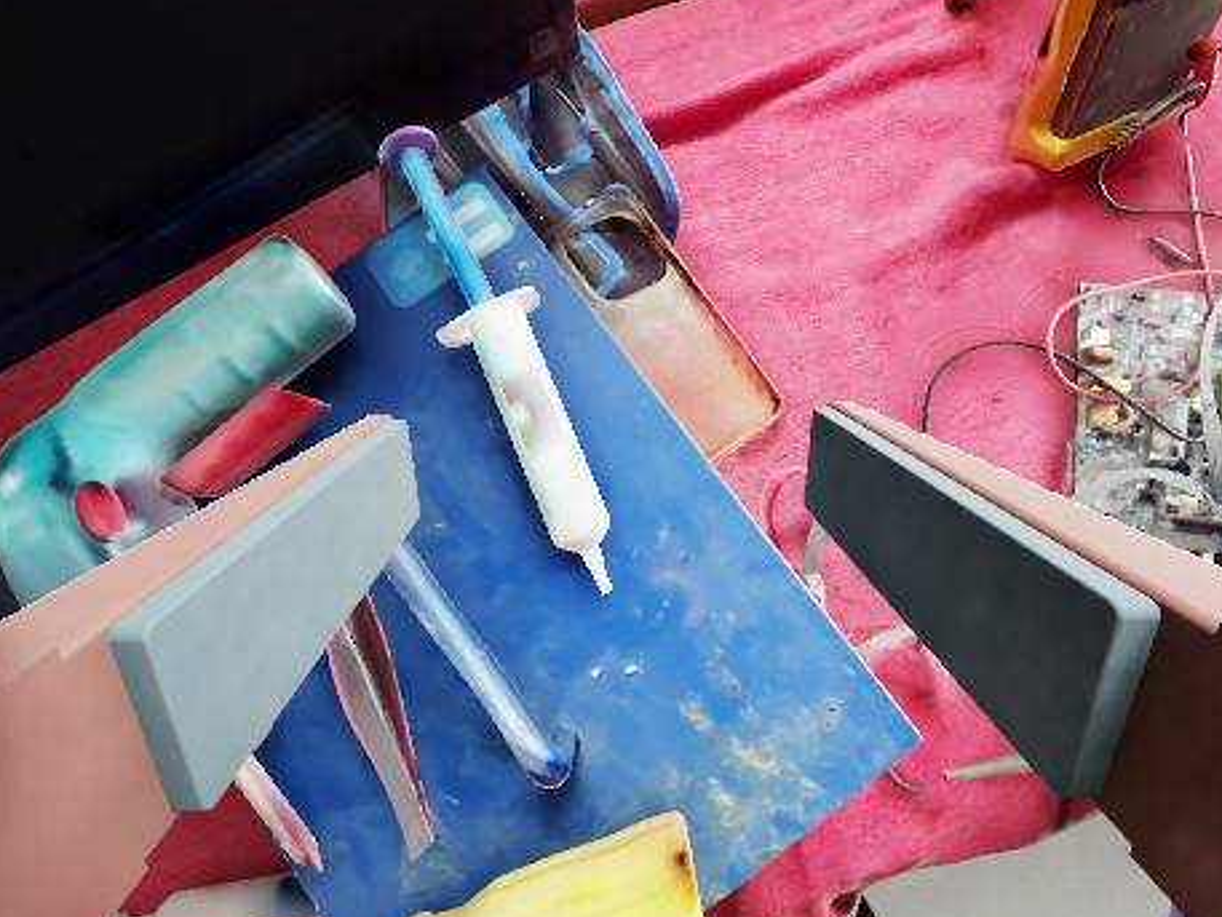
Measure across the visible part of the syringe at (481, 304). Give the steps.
Real size ~ 14.5 cm
Endpoints: (386, 139), (608, 526)
Size in pixels = sqrt((608 - 386)**2 + (526 - 139)**2) = 446 px
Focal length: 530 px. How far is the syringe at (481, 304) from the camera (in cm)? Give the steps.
Distance = focal length * real size / size in pixels = 530 * 14.5 / 446 = 17.2 cm
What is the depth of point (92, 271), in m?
0.247
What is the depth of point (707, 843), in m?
0.165
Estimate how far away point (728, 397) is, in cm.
31.2
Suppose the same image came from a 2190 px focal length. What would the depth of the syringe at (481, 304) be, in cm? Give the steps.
Distance = focal length * real size / size in pixels = 2190 * 14.5 / 446 = 71.2 cm
